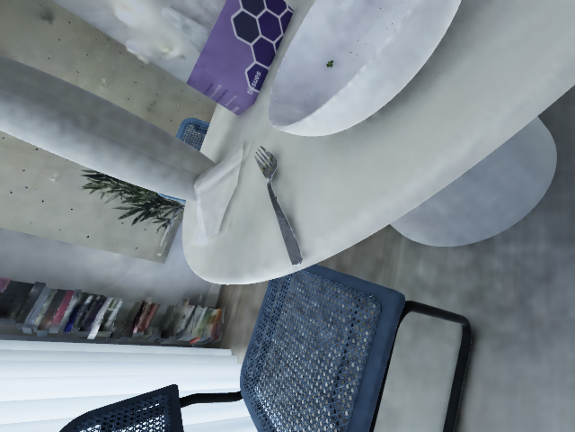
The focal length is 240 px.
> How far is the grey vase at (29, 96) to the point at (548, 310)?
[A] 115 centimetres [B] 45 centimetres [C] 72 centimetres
A
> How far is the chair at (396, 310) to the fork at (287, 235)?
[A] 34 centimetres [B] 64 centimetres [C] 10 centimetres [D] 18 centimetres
A
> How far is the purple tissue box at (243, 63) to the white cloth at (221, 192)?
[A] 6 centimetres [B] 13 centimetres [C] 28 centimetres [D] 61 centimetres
C
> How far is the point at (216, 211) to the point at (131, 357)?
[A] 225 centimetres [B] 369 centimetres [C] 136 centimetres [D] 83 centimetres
C
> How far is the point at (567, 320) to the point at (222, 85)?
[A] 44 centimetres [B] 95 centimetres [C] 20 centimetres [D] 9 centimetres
B
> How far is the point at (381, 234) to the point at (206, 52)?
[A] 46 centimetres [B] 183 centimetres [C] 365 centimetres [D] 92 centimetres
D
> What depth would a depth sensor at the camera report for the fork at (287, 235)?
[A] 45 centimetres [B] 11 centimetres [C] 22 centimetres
C
